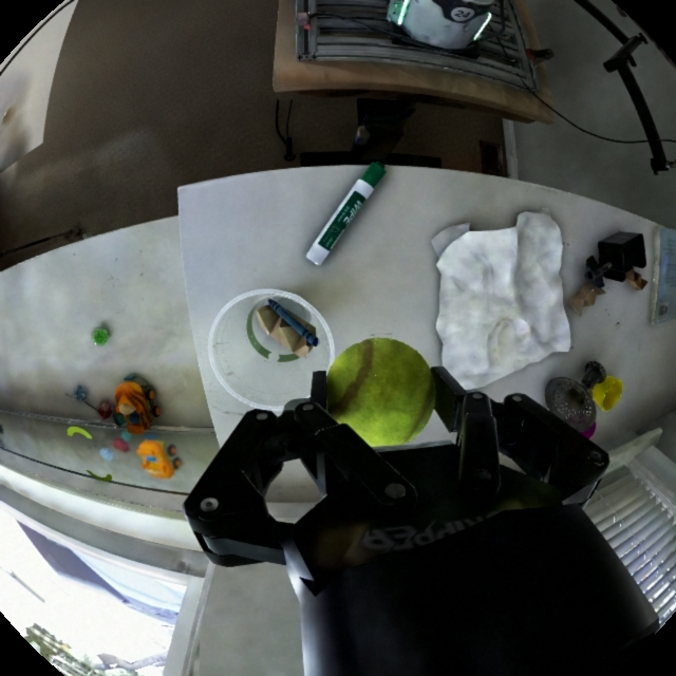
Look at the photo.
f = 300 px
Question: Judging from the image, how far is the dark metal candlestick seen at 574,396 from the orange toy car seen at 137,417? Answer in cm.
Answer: 81.5 centimetres

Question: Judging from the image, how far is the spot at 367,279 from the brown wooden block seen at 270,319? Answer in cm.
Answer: 10.7 centimetres

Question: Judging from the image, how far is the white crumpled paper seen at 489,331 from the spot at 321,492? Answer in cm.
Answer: 29.5 centimetres

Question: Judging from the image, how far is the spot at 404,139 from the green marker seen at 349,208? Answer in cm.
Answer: 124.1 centimetres

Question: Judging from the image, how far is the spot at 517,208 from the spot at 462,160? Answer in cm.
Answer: 122.9 centimetres

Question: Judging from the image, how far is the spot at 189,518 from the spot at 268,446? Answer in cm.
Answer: 4.9 centimetres

